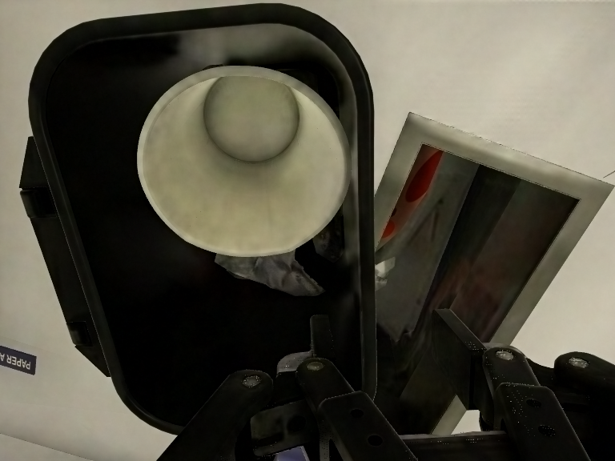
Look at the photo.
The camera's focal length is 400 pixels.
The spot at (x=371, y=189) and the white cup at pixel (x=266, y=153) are 0.134 m apart.
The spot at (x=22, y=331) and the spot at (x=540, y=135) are 0.494 m apart.
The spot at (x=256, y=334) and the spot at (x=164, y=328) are 0.060 m apart.
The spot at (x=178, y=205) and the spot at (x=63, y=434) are 0.412 m apart.
